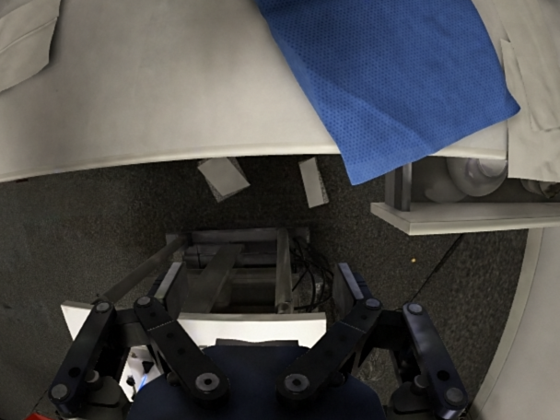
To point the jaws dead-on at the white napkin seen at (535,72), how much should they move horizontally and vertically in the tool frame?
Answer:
right 36.2 cm, up 19.0 cm
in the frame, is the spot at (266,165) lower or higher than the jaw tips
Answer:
higher
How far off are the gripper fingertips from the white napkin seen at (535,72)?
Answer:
42.7 cm
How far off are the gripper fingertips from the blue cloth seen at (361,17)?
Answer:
26.6 cm
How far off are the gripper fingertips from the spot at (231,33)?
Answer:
24.3 cm
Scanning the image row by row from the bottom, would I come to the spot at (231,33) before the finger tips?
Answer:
no
